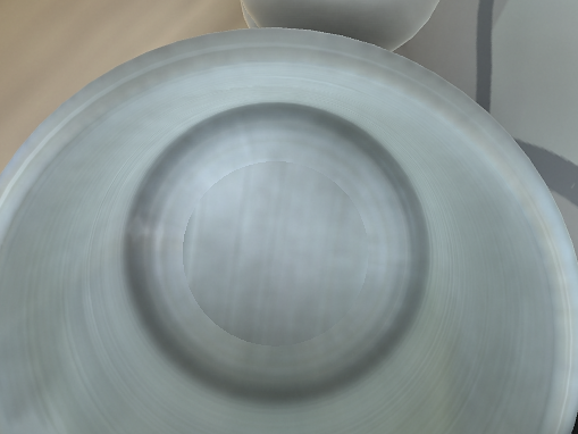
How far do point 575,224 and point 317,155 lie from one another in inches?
4.01

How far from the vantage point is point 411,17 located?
0.103 meters

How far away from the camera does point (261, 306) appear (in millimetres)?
184

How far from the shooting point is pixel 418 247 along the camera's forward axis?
182mm

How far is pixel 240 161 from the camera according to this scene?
0.589ft

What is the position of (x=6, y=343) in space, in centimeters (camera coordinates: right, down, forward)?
(-4.3, 1.9, 10.3)

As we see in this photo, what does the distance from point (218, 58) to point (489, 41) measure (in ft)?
0.503

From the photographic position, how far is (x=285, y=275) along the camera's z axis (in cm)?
18.3

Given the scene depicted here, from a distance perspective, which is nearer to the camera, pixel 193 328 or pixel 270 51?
pixel 270 51

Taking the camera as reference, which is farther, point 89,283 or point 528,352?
point 89,283

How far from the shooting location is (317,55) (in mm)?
90

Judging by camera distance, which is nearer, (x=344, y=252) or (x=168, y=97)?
(x=168, y=97)

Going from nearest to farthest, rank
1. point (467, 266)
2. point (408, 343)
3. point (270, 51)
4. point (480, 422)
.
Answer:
point (270, 51) < point (480, 422) < point (467, 266) < point (408, 343)

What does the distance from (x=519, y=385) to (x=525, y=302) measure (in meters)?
0.013

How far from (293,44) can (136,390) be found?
0.314 ft

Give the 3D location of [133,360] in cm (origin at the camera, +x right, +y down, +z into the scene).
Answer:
(-3.7, 3.4, 16.2)

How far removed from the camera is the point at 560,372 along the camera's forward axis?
9.6 centimetres

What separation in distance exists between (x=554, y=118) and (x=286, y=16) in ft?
0.490

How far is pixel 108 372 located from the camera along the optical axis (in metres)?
0.146

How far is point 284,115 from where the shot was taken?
0.584 feet

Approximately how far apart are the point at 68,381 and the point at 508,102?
163mm

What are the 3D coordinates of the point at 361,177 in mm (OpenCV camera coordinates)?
(19, -10, 180)

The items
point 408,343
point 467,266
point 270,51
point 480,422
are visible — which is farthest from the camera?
point 408,343
